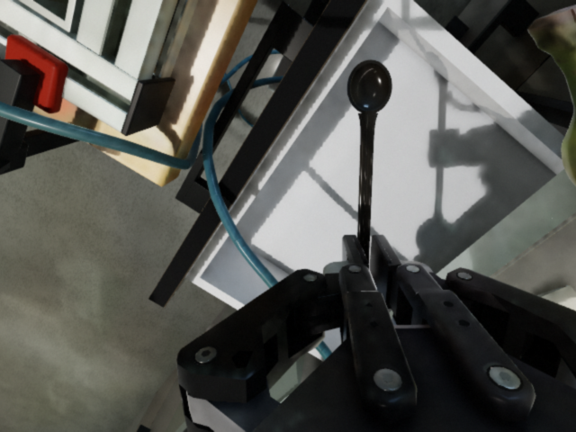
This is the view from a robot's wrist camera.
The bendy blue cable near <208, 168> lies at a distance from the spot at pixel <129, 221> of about 1224 mm.
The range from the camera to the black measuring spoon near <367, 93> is 153 mm.
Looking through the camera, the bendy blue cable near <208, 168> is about 260 mm away.
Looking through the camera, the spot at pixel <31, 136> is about 222 mm away.
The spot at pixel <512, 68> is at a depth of 368 mm.
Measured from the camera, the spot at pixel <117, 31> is 182 mm away.
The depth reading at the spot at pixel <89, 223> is 1377 mm.
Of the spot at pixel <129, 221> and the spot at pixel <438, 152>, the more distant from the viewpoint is the spot at pixel <129, 221>.
